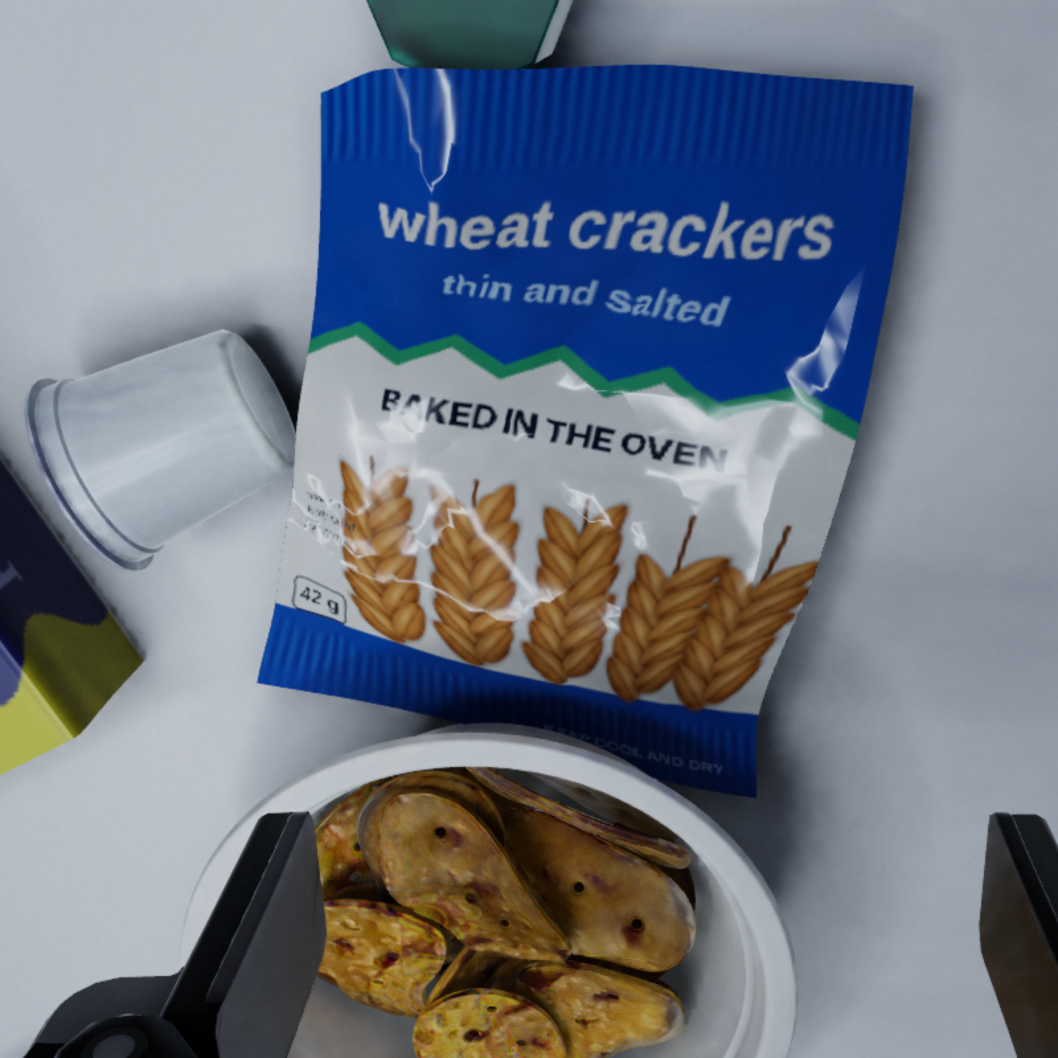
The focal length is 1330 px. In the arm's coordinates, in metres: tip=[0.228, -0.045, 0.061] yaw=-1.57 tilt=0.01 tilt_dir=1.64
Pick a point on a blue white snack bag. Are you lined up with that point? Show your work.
Blue white snack bag: at (675, 332)
Where the gripper would land: (669, 462)
Offset right in the picture ≈ 0.002 m
Offset up in the picture ≈ 0.033 m
Picture right, in the arm's axes = (cos(yaw), sin(yaw)) = (cos(-1.57), sin(-1.57)) = (0.001, -1.000)
Picture up, in the arm's axes = (-sin(yaw), cos(yaw)) = (1.000, 0.001)
Move = offset right × picture right + offset up × picture up = 0.002 × (0.001, -1.000) + 0.033 × (1.000, 0.001) = (0.033, -0.002) m
Goal = tip + move = (0.228, -0.045) + (0.033, -0.002) = (0.261, -0.047) m
Distance to move = √(0.033² + (-0.002)²) = 0.033 m
Lined up (within 0.02 m)? 0.033 ≥ 0.02, so no
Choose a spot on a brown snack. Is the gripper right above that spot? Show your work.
Brown snack: at (411, 847)
Where the gripper would land: (669, 462)
Offset right in the picture ≈ -0.067 m
Offset up in the picture ≈ -0.100 m
Picture right, in the arm's axes = (cos(yaw), sin(yaw)) = (cos(-1.57), sin(-1.57)) = (0.001, -1.000)
Picture up, in the arm's axes = (-sin(yaw), cos(yaw)) = (1.000, 0.001)
Move = offset right × picture right + offset up × picture up = -0.067 × (0.001, -1.000) + (-0.100) × (1.000, 0.001) = (-0.100, 0.067) m
Goal = tip + move = (0.228, -0.045) + (-0.100, 0.067) = (0.128, 0.022) m
Distance to move = √((-0.100)² + 0.067²) = 0.120 m
Lined up (within 0.02 m)? 0.120 ≥ 0.02, so no
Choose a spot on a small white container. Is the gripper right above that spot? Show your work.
Small white container: at (169, 462)
Where the gripper would land: (669, 462)
Offset right in the picture ≈ -0.112 m
Offset up in the picture ≈ 0.007 m
Picture right, in the arm's axes = (cos(yaw), sin(yaw)) = (cos(-1.57), sin(-1.57)) = (0.001, -1.000)
Picture up, in the arm's axes = (-sin(yaw), cos(yaw)) = (1.000, 0.001)
Move = offset right × picture right + offset up × picture up = -0.112 × (0.001, -1.000) + 0.007 × (1.000, 0.001) = (0.007, 0.112) m
Goal = tip + move = (0.228, -0.045) + (0.007, 0.112) = (0.235, 0.067) m
Distance to move = √(0.007² + 0.112²) = 0.112 m
Lined up (within 0.02 m)? 0.112 ≥ 0.02, so no
